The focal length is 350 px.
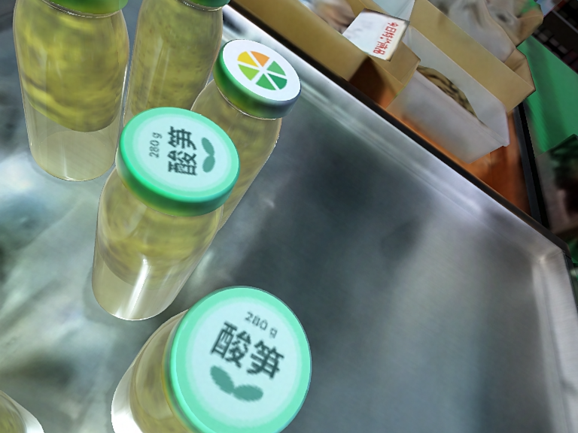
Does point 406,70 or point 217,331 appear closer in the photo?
point 217,331

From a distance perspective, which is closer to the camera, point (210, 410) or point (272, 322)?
point (210, 410)

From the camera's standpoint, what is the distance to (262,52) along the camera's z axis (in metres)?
0.22

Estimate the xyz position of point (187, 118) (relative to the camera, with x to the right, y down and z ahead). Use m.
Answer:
(-0.047, -0.045, 0.163)

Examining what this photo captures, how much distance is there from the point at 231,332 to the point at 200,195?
2.19 inches

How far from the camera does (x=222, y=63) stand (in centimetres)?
19.4

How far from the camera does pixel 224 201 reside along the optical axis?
16.2 cm

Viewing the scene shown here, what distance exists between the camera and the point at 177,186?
0.466 ft

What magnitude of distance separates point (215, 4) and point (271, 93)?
91 mm

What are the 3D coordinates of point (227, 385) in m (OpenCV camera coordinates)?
(-0.020, 0.054, 0.114)

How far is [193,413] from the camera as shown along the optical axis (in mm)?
105

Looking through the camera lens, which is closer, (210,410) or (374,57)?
(210,410)

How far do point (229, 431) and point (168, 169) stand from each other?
0.10 m

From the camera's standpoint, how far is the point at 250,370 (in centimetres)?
11.9

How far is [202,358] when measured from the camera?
114 mm

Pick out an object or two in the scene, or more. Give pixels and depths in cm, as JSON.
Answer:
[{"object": "white price card", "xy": [378, 37], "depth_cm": 57.5}, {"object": "filled jar", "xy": [65, 135], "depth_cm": 24.4}]

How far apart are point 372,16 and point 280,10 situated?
17.4 centimetres

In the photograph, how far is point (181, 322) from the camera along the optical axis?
0.384 feet
